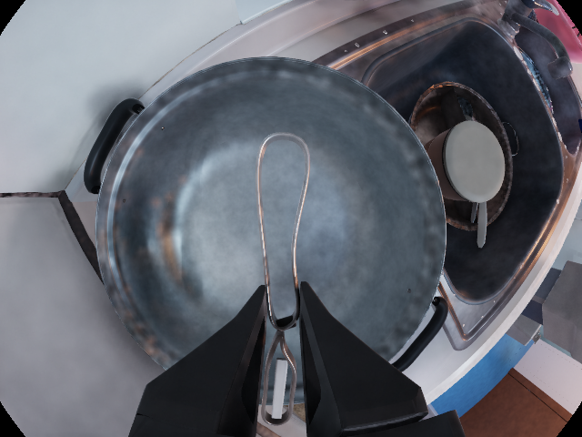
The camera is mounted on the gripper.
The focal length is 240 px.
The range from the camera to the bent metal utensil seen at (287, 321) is 11 centimeters.
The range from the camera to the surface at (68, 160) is 15 centimeters.
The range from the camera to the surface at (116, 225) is 16 centimeters.
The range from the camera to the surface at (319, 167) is 23 centimeters.
